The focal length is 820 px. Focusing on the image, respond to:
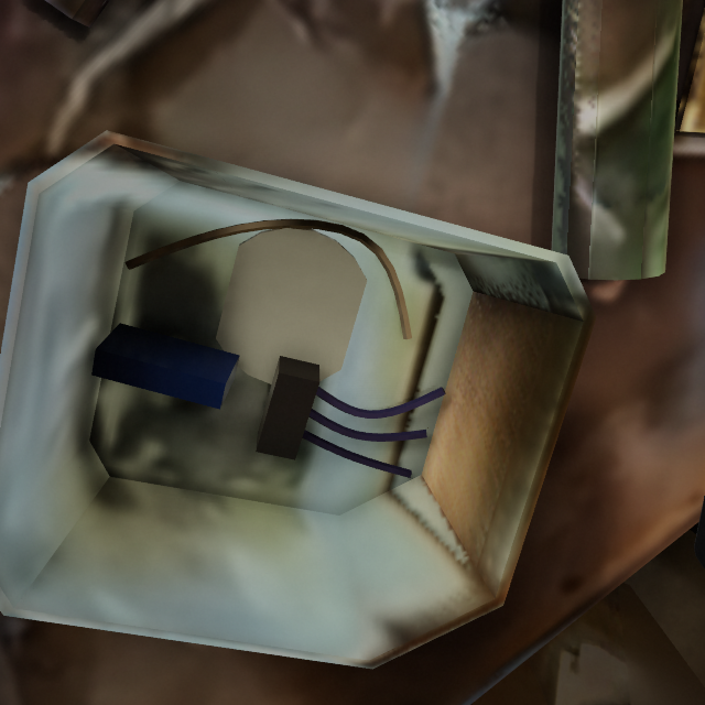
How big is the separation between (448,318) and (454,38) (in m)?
0.04

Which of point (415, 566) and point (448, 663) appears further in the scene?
point (448, 663)

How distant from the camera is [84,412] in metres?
0.12

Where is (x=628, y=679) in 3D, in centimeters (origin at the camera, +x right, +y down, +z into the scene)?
(24.4, 28.9, 72.4)

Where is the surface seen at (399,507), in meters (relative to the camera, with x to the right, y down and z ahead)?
(0.007, 0.024, 0.126)

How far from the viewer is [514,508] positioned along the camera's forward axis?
0.336ft

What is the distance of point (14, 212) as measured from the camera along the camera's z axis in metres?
0.12

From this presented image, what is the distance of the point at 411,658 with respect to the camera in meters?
0.14

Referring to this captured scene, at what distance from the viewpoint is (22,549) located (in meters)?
0.10

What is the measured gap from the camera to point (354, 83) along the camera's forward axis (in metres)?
0.12

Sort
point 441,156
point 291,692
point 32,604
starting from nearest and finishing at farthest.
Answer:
1. point 32,604
2. point 441,156
3. point 291,692

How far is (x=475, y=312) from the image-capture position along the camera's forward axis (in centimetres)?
12.1

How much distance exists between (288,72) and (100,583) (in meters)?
0.07

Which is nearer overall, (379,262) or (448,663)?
(379,262)

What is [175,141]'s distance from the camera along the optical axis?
117 mm

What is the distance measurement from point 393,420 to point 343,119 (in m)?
0.05

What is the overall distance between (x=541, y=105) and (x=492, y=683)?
0.10 m
